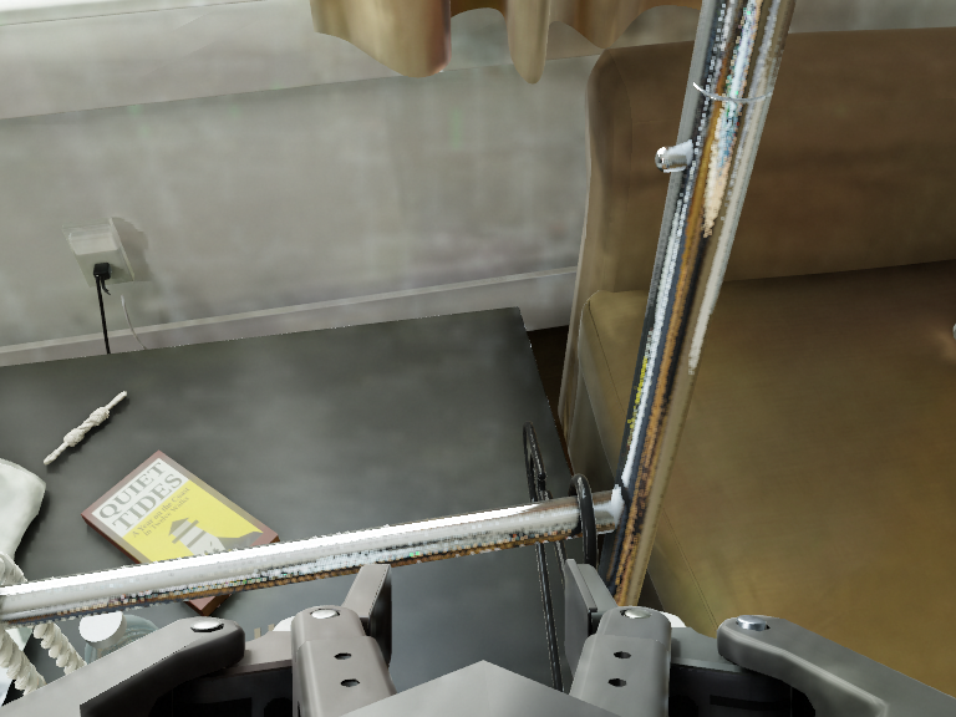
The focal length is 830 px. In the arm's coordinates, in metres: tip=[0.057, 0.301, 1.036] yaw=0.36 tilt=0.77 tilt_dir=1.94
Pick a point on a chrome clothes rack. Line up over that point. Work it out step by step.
Chrome clothes rack: at (722, 96)
Where the gripper would land: below the image
Gap right in the image ~ 0.071 m
Gap up in the image ~ 0.126 m
Image right, in the arm's axes = (cos(yaw), sin(yaw)) = (cos(0.36), sin(0.36)) = (0.936, 0.352)
Image up, in the arm's axes = (-sin(yaw), cos(yaw)) = (-0.352, 0.936)
Move = gap right * image right + gap up * image up = 0.071 * (0.936, 0.352) + 0.126 * (-0.352, 0.936) = (0.022, 0.143) m
Target = tip + move = (0.057, 0.301) + (0.022, 0.143) = (0.079, 0.444) m
Distance to move = sqrt(0.022**2 + 0.143**2) = 0.145 m
Already lined up (within 0.02 m)? 0.145 >= 0.02, so no
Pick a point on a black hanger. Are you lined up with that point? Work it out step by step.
Black hanger: at (586, 512)
Where the gripper would land: below the image
Gap right in the image ~ 0.052 m
Gap up in the image ~ 0.129 m
Image right, in the arm's axes = (cos(yaw), sin(yaw)) = (cos(0.36), sin(0.36)) = (0.936, 0.352)
Image up, in the arm's axes = (-sin(yaw), cos(yaw)) = (-0.352, 0.936)
Move = gap right * image right + gap up * image up = 0.052 * (0.936, 0.352) + 0.129 * (-0.352, 0.936) = (0.003, 0.139) m
Target = tip + move = (0.057, 0.301) + (0.003, 0.139) = (0.060, 0.440) m
Distance to move = sqrt(0.003**2 + 0.139**2) = 0.139 m
Lined up (within 0.02 m)? 0.139 >= 0.02, so no
